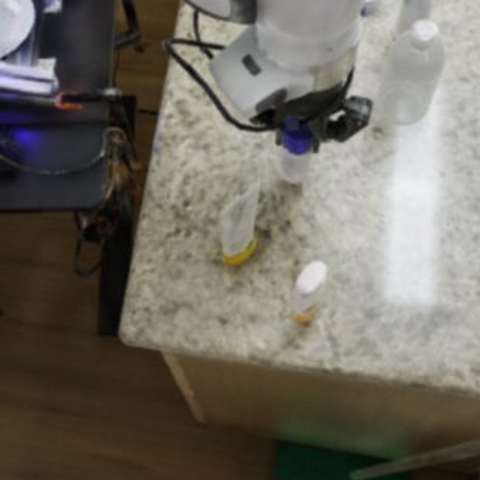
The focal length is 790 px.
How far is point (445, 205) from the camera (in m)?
0.933
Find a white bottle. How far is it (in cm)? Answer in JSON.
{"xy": [312, 284], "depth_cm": 79.9}
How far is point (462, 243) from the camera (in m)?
0.910
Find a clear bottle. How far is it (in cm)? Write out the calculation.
Position in the image: (412, 96)
Edges: (382, 72), (436, 86)
Size in the image = √((436 − 382)² + (86 − 72)²) = 56 px
Real size ≈ 6.2 cm
Distance from the camera = focal length × real size / size in the image = 790 × 6.2 / 56 = 87.5 cm
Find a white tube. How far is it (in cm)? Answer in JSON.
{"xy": [242, 217], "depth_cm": 85.6}
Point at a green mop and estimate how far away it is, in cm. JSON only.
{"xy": [342, 466], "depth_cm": 157.4}
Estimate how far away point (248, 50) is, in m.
0.699
